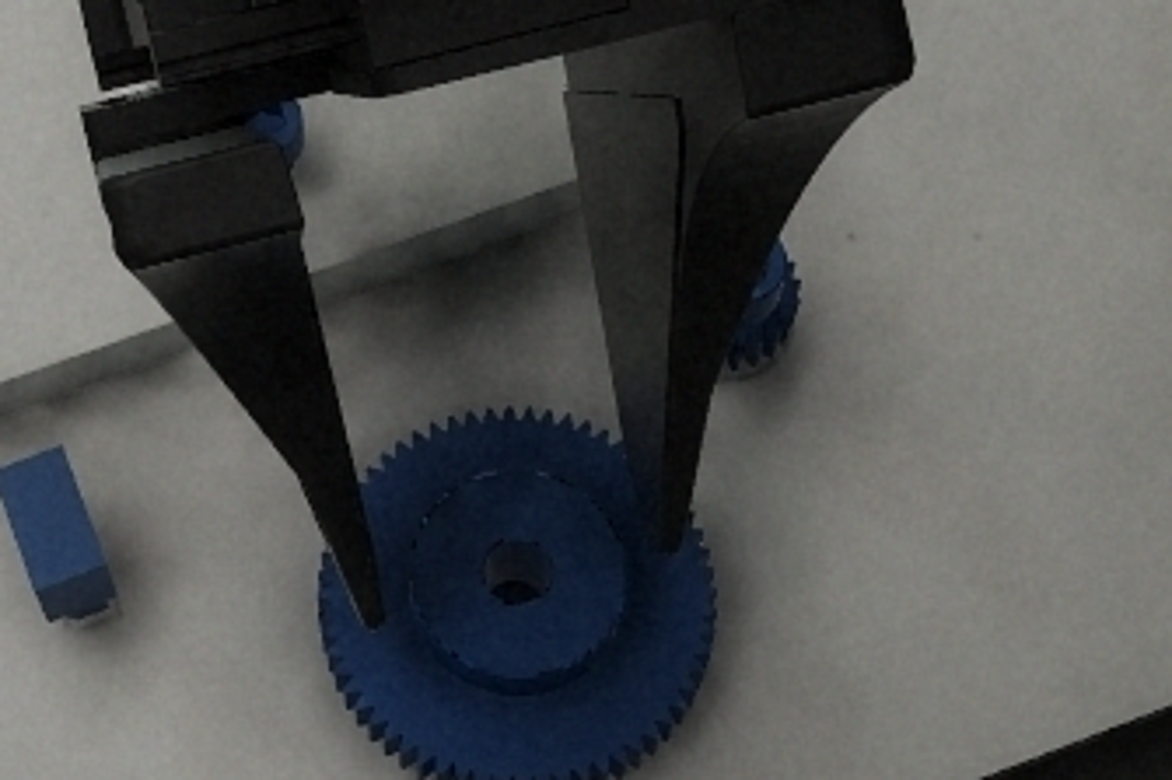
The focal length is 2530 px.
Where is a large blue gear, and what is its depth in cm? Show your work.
Pixel: (641, 659)
Edges: (374, 468), (657, 751)
Span in pixels = √((657 − 374)² + (751 − 468)²) = 400 px
Actual span ≈ 6.2 cm
Depth = focal length × actual span / span in pixels = 2530 × 6.2 / 400 = 39.2 cm
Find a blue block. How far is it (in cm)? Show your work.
Pixel: (43, 505)
Edges: (26, 458), (83, 614)
Span in pixels = √((83 − 26)² + (614 − 458)²) = 166 px
Actual span ≈ 2.7 cm
Depth = focal length × actual span / span in pixels = 2530 × 2.7 / 166 = 41.2 cm
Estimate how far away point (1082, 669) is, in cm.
39.7
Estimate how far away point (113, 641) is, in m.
0.41
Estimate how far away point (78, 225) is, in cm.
42.9
